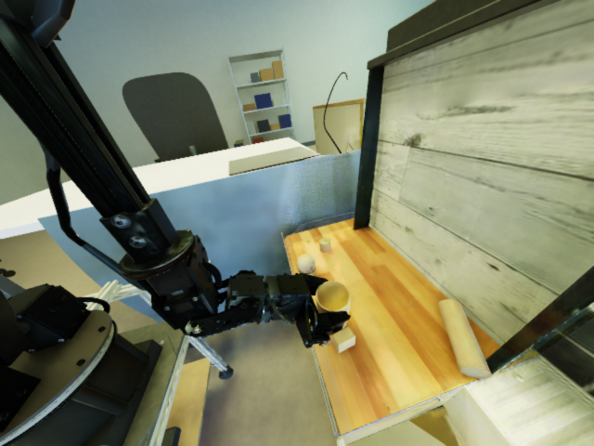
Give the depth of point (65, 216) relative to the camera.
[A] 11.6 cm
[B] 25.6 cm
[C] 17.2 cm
A
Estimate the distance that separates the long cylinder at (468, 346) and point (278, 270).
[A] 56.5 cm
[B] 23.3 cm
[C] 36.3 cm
A
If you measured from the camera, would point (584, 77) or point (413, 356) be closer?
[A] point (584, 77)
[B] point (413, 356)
A
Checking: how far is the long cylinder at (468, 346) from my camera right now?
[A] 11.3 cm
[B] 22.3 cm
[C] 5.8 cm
B
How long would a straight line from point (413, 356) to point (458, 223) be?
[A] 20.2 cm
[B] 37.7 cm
A
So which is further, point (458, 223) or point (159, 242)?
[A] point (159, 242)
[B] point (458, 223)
B
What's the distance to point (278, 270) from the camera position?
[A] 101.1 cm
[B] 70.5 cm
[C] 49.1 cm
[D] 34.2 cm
B
